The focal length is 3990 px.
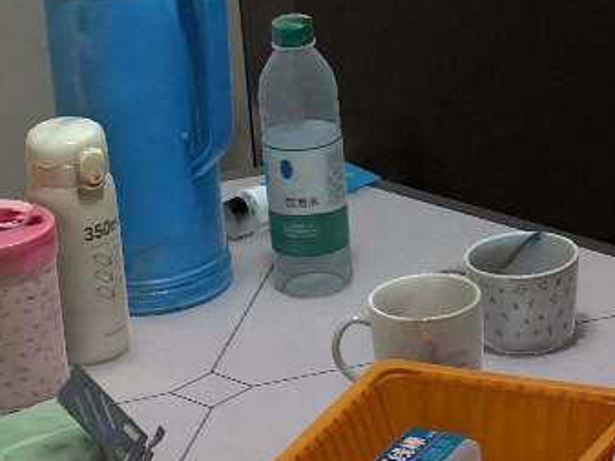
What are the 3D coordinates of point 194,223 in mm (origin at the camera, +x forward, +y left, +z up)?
(2994, 85, 5)

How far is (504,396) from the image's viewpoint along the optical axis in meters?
2.70

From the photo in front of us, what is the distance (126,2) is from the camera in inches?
114.55

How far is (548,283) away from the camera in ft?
9.37

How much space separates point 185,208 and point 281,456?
40.5cm

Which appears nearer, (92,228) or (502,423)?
(502,423)

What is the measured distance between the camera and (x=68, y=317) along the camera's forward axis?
9.548 feet

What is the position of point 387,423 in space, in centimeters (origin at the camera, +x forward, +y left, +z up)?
(272.5, -5.5, -13.2)

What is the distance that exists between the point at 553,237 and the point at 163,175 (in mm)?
295

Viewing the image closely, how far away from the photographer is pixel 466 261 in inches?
113.48

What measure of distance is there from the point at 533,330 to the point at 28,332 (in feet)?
1.19

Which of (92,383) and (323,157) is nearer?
(92,383)

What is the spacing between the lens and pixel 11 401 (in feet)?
9.39

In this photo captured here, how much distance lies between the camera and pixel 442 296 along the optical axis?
2.83 m

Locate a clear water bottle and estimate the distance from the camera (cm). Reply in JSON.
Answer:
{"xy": [309, 239], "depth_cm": 298.5}

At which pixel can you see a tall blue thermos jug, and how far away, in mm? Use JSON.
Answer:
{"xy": [143, 15], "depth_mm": 2916}

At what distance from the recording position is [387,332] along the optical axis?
2.77 meters

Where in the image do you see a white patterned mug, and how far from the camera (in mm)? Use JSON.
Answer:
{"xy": [515, 281], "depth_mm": 2851}

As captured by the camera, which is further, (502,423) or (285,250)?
(285,250)

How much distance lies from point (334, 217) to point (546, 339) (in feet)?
0.68
